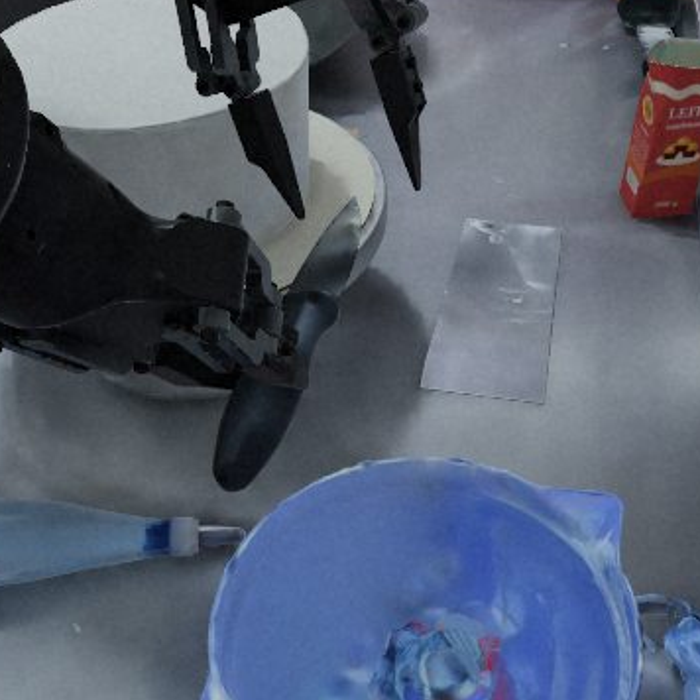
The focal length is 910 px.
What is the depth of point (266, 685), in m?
0.460
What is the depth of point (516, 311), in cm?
71.5
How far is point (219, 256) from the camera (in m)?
0.253
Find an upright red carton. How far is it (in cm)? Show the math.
Position in the image: (679, 158)
Edge pixels: (660, 215), (696, 39)
Span in the image = sqrt((696 - 660)**2 + (215 - 39)**2) = 180 px
Real span ~ 14.4 cm
Depth = focal length * real span / span in the image = 910 * 14.4 / 180 = 72.8 cm
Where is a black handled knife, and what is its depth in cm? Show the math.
Position in the image: (254, 406)
Edge pixels: (218, 425), (278, 445)
Span in the image = sqrt((278 - 218)**2 + (445 - 425)**2) = 63 px
Real span ~ 2.5 cm
Depth = focal length * real span / span in the image = 910 * 2.5 / 63 = 36.1 cm
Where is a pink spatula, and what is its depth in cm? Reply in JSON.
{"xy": [435, 667], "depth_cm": 43.8}
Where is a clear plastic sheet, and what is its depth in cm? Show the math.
Position in the image: (498, 354)
Edge pixels: (442, 302), (553, 316)
Span in the image = sqrt((553 - 442)**2 + (316 - 302)**2) = 112 px
Real span ~ 8.7 cm
Depth = focal length * real span / span in the image = 910 * 8.7 / 112 = 70.7 cm
